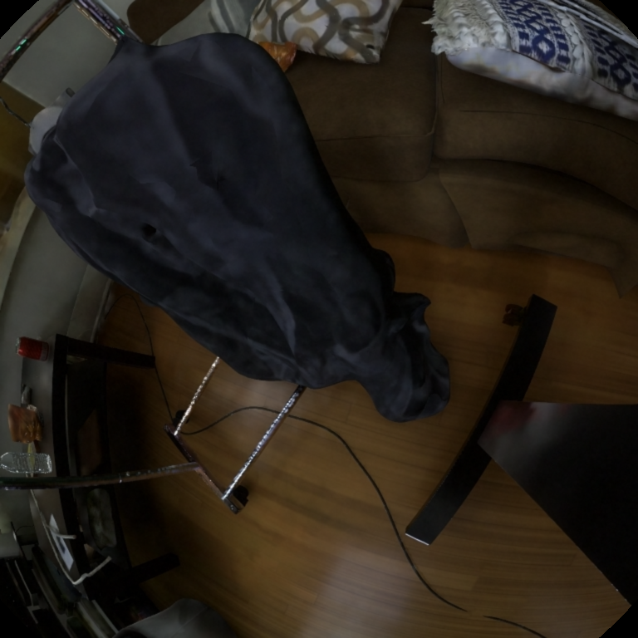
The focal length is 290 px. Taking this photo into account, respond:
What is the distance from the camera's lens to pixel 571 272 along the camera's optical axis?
60.6 centimetres

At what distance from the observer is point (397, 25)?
0.448 metres

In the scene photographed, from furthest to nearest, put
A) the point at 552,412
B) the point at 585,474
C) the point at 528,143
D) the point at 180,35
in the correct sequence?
the point at 180,35 → the point at 528,143 → the point at 552,412 → the point at 585,474

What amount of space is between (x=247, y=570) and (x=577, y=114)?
1.403 meters

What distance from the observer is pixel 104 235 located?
0.918ft

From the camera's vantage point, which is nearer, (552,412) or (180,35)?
(552,412)

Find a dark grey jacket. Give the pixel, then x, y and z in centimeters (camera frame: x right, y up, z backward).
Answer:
[237,244], at (-7.3, 6.7, -25.0)

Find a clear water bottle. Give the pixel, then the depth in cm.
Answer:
(31, 461), 49.0 cm

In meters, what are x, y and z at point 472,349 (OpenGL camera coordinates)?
(0.391, -0.077, -0.675)

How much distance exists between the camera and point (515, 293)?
662mm

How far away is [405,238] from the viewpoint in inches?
32.01

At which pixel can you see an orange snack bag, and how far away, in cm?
(20, 428), 54.0 cm

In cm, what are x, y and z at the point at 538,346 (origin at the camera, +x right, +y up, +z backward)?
(48.0, -6.1, -51.3)

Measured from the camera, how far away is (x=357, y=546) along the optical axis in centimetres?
63.1

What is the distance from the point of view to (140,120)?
0.135 metres

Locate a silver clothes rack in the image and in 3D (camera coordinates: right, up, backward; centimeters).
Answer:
[238, 501], at (-22.9, -52.0, -70.2)

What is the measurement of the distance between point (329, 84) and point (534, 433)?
0.650 metres

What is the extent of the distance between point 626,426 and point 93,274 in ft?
5.984

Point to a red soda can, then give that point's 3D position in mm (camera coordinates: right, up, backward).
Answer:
[43, 352], at (-890, -109, -644)

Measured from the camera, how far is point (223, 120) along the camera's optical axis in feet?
0.494

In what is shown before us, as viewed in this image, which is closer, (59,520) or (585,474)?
(585,474)

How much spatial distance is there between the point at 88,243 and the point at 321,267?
0.995 feet
